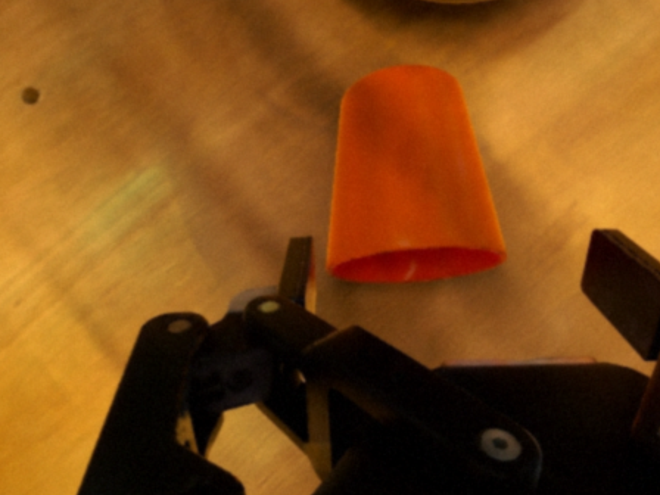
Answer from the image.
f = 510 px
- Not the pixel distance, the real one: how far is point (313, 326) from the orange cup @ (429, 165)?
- 11.2 cm
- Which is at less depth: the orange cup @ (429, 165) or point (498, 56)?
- the orange cup @ (429, 165)
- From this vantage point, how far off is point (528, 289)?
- 25.8 cm
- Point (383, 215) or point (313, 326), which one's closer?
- point (313, 326)
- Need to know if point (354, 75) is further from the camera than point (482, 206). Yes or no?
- yes
